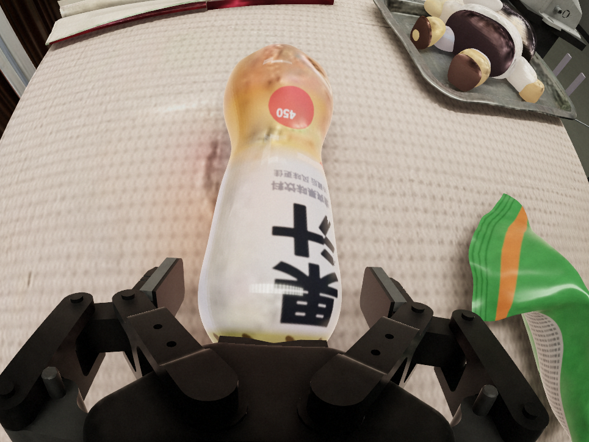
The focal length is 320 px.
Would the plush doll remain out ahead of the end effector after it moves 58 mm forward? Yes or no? Yes
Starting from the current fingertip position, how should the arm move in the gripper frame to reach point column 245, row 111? Left: 15 mm / up: 79 mm / forward: 27 mm
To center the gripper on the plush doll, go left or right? Right
